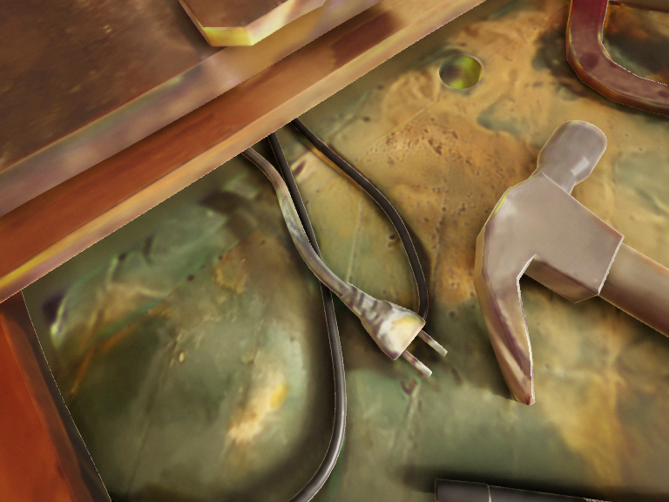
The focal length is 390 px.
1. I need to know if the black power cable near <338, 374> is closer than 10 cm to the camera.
nope
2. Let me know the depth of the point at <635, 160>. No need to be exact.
~22 cm
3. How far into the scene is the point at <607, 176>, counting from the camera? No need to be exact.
~22 cm
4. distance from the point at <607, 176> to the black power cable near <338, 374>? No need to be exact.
~19 cm
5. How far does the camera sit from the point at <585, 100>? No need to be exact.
~24 cm
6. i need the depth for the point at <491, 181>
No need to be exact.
~23 cm
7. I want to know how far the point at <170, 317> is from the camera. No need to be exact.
~22 cm
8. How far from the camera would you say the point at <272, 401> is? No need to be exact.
~20 cm
